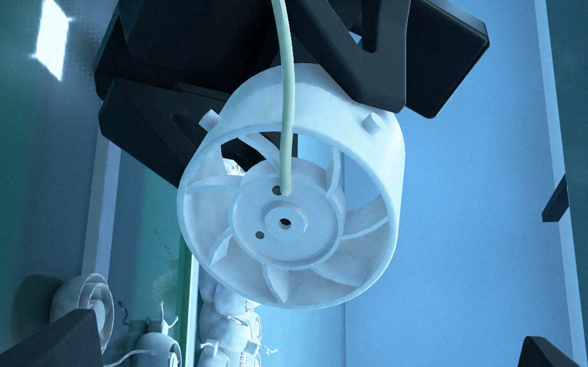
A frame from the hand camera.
**Question:** Can you measure the white fan housing near <288, 264> to pixel <69, 156>? A rough figure will do. Write numbers in words.
**Answer:** forty-four centimetres

**Question:** Report the depth value at the white fan housing near <288, 264>. A rough figure will do. Write numbers in words.
**Answer:** seventeen centimetres

**Question:** From this vantage point, how far off is pixel <478, 54>? A rough figure will do. Write numbers in words.
**Answer:** twenty-eight centimetres

**Question:** Given pixel <69, 156> and pixel <571, 110>, return the one farther from the camera.
**Answer:** pixel <571, 110>

